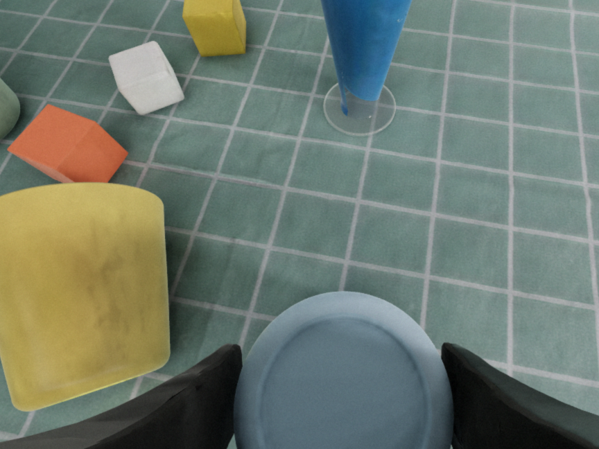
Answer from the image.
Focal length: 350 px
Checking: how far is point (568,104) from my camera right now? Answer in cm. 22.3 centimetres.
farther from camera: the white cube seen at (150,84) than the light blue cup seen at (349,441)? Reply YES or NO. YES.
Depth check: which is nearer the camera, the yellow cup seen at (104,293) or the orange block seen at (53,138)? The yellow cup.
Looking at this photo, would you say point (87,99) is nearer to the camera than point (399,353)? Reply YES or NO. NO.
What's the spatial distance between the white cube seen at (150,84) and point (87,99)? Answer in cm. 6.5 centimetres.
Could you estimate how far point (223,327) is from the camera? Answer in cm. 20.1 centimetres.
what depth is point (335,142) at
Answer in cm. 23.3 centimetres.
